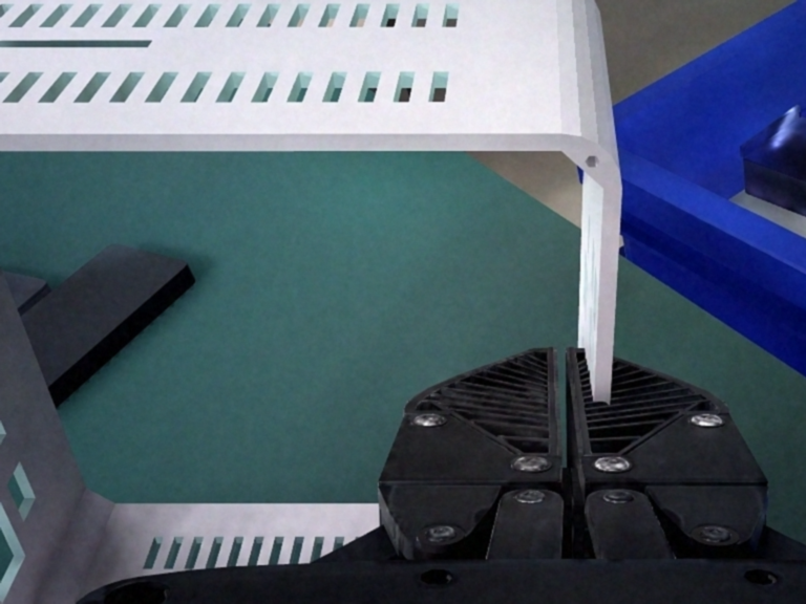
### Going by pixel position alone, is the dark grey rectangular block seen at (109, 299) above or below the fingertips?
above

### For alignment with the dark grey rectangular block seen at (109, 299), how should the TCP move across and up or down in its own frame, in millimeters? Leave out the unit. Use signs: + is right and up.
[-195, -27]

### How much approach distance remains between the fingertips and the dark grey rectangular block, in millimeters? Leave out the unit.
242

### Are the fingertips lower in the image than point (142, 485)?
no

